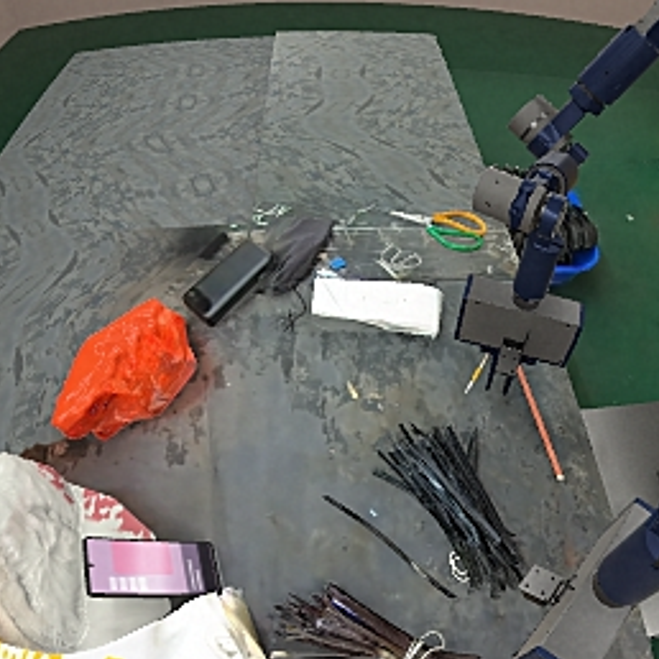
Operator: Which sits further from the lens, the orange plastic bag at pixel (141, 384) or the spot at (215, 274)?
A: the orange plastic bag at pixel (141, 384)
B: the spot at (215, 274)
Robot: B: the spot at (215, 274)
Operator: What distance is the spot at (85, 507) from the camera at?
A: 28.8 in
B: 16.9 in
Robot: A: 28.8 in
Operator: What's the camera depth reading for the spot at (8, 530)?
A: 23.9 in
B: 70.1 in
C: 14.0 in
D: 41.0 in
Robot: A: 23.9 in
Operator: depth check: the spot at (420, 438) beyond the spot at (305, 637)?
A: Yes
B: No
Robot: A: Yes
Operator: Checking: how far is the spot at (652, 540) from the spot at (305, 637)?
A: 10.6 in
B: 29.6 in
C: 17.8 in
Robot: C: 17.8 in
